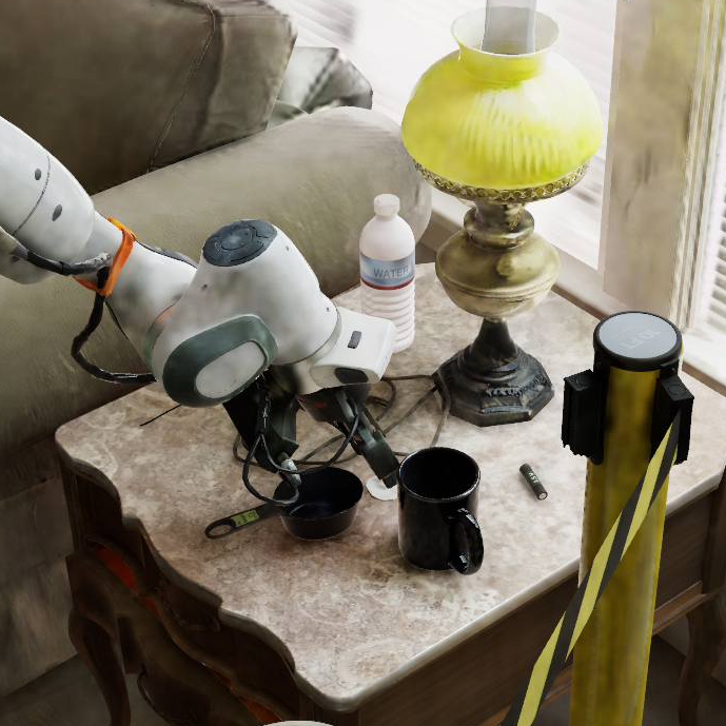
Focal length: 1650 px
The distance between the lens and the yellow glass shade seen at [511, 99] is 1.6 metres.
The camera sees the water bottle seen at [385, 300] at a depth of 1.9 metres.
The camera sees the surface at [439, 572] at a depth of 1.7 metres.
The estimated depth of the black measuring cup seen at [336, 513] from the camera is 1.7 metres.
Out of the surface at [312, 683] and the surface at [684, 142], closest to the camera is the surface at [312, 683].
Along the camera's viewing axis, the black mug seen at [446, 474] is 1.7 metres out.
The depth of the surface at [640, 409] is 1.2 metres.
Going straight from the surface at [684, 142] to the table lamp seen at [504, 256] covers 0.3 metres.
